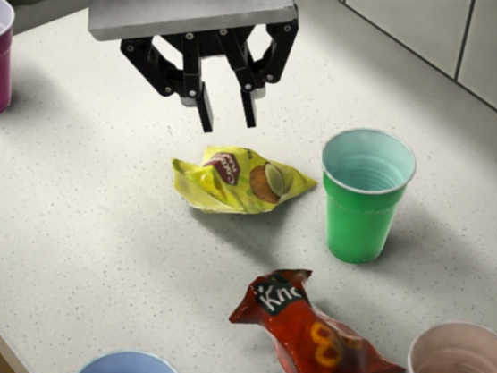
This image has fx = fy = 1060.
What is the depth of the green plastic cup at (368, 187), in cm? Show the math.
Actual size ≈ 13.5 cm
Edge pixels: (368, 128), (368, 262)
Size in the image = 262 - 128 = 134 px
Distance from the camera = focal length * actual size / size in the image = 1060 * 13.5 / 134 = 106.8 cm
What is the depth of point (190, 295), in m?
1.037
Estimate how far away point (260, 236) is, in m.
1.098
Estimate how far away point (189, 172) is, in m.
1.059
